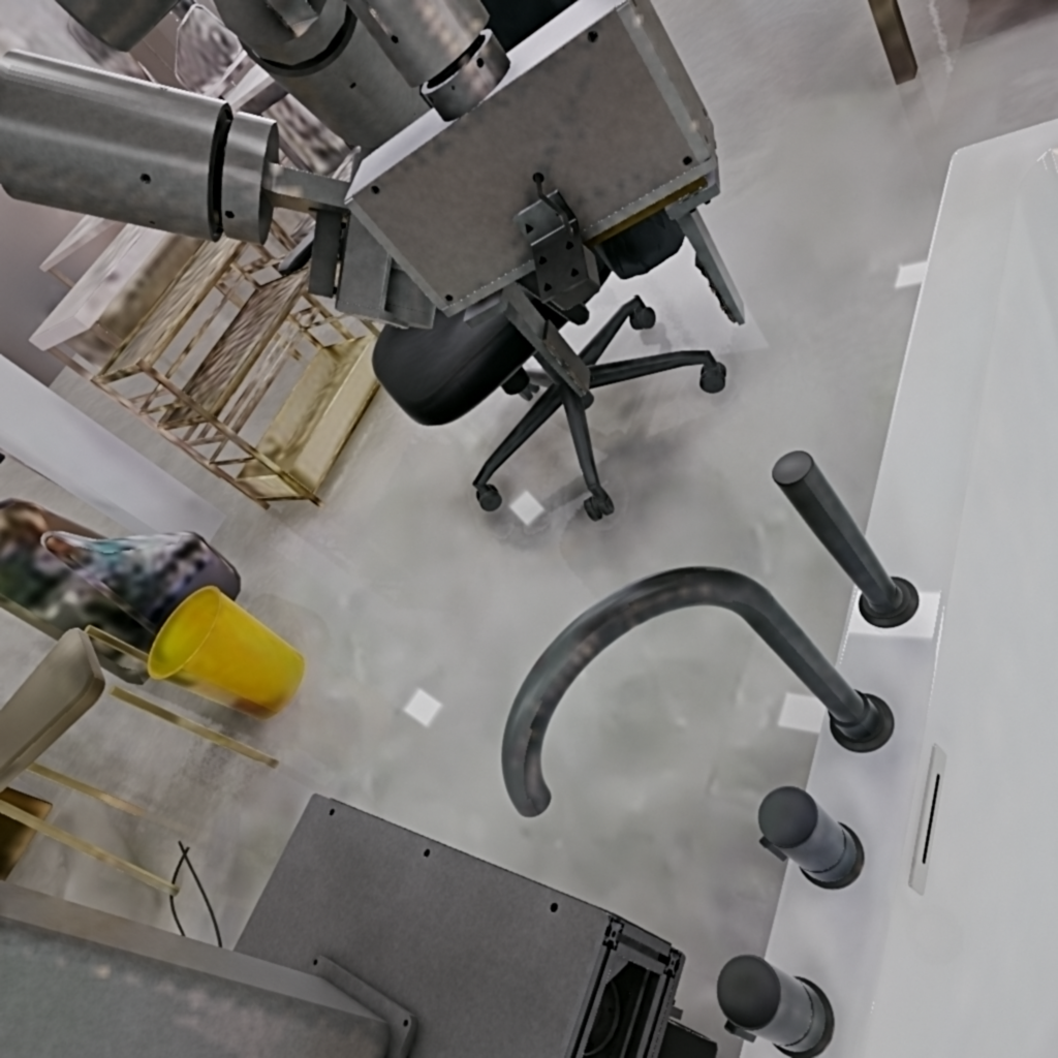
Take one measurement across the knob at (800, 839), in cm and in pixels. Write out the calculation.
Actual size ~ 4.4 cm
Edge pixels: (780, 860), (828, 813)
Size in the image = sqrt((828 - 780)**2 + (860 - 813)**2) = 67 px
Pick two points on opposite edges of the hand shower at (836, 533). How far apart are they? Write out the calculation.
Actual size ~ 2.7 cm
Edge pixels: (822, 544), (855, 521)
Size in the image = sqrt((855 - 822)**2 + (544 - 521)**2) = 40 px
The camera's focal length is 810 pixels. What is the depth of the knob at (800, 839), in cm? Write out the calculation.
Distance = focal length * actual size / size in the image = 810 * 4.4 / 67 = 53.2 cm
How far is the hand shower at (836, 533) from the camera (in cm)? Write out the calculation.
Distance = focal length * actual size / size in the image = 810 * 2.7 / 40 = 54.7 cm
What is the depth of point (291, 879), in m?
1.07
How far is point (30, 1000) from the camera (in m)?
0.59
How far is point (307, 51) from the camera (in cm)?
40.2
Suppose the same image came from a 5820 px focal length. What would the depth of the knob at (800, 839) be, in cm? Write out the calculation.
Distance = focal length * actual size / size in the image = 5820 * 4.4 / 67 = 382.2 cm
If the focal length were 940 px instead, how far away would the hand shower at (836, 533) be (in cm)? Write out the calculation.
Distance = focal length * actual size / size in the image = 940 * 2.7 / 40 = 63.5 cm
